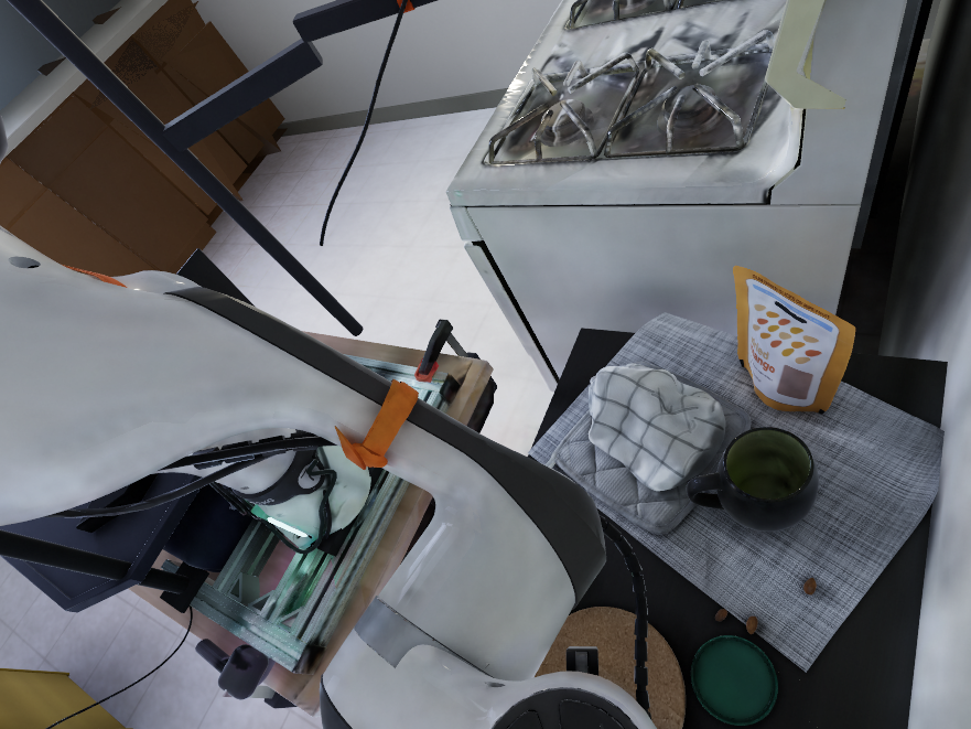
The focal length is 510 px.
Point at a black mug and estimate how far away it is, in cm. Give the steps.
Position in the image: (764, 471)
Endpoints: (737, 522), (780, 429)
Apparent size = sqrt((780 - 737)^2 + (522 - 429)^2) = 102 px
Actual size: about 11.4 cm
Distance = focal length * actual size / apparent size = 510 * 11.4 / 102 = 57.0 cm
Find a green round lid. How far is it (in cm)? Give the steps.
Position in the image: (724, 673)
Endpoints: (705, 709), (763, 651)
Apparent size = sqrt((763 - 705)^2 + (709 - 651)^2) = 82 px
Actual size: about 8.8 cm
Distance = focal length * actual size / apparent size = 510 * 8.8 / 82 = 54.7 cm
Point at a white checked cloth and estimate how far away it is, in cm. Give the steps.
Position in the image: (681, 443)
Endpoints: (596, 374), (708, 465)
Apparent size = sqrt((708 - 596)^2 + (465 - 374)^2) = 144 px
Actual size: about 18.4 cm
Distance = focal length * actual size / apparent size = 510 * 18.4 / 144 = 65.2 cm
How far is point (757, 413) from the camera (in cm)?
67.6
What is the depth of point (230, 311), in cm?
21.6
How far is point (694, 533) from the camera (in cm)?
63.2
